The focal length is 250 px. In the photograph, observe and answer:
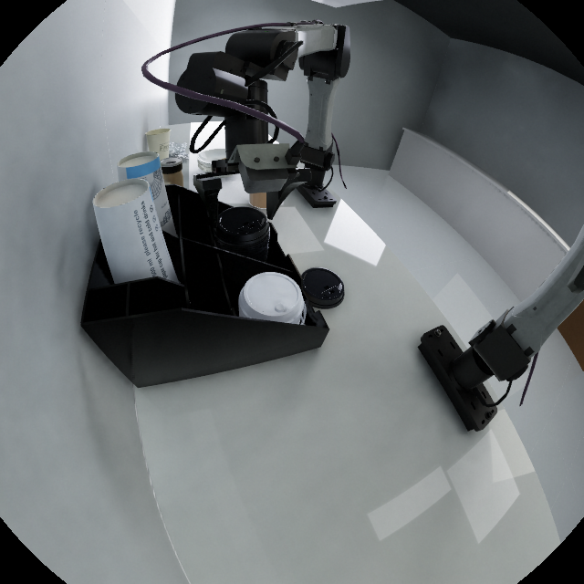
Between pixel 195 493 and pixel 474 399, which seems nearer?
pixel 195 493

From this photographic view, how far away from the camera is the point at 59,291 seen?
14.4 centimetres

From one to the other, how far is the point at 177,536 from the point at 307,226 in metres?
0.623

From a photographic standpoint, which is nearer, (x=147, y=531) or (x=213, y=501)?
(x=147, y=531)

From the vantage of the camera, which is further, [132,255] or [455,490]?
[455,490]

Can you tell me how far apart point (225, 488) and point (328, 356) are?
23.4 cm

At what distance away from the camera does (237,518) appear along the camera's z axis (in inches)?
7.94

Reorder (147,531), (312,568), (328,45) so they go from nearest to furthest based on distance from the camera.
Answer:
(147,531) < (312,568) < (328,45)

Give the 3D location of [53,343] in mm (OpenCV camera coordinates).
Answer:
(-170, 37, 122)

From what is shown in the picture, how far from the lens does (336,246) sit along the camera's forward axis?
553mm

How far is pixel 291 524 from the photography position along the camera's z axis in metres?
0.206

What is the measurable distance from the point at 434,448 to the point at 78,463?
1.368ft

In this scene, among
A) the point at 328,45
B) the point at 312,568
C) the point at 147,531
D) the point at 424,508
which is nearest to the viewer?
the point at 147,531

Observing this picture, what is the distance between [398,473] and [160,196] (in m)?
0.488

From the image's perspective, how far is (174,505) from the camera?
19.6 cm

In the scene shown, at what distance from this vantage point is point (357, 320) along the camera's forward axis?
0.423m

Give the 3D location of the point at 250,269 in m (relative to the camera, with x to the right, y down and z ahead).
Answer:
(-0.063, -0.034, 0.378)

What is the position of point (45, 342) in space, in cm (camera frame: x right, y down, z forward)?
(-16.7, 3.4, 11.1)

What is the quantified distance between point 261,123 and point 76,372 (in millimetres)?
325

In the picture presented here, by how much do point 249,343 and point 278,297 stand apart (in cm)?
7.7

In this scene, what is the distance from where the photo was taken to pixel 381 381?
0.352 m

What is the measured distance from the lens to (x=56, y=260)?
0.464 ft

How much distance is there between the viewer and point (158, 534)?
0.149m
